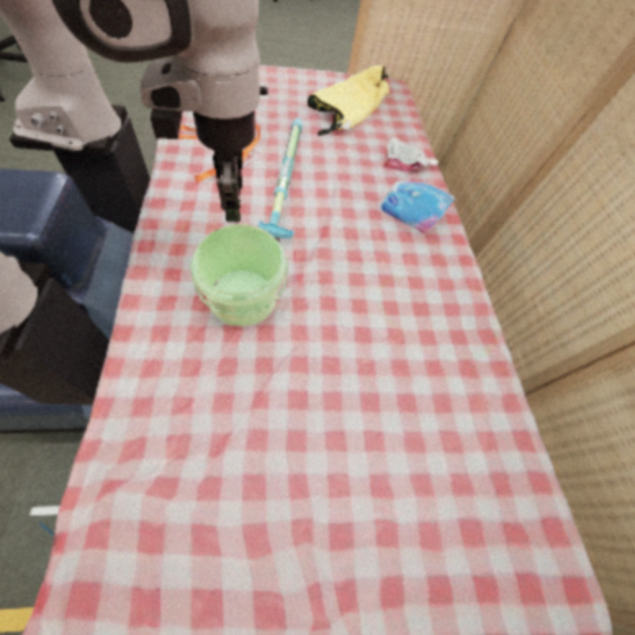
- Estimate how far from the lens the yellow cloth at <339, 99> is.
A. 37.9 in
B. 54.2 in
- A. 37.9 in
- please estimate depth for the toy water gun at <272, 228>
A. 13.4 in
B. 28.2 in
- B. 28.2 in
- How far away from the viewer does the light green bucket at <244, 298> sit?
A. 7.1 in
B. 20.5 in
C. 12.1 in
- B. 20.5 in
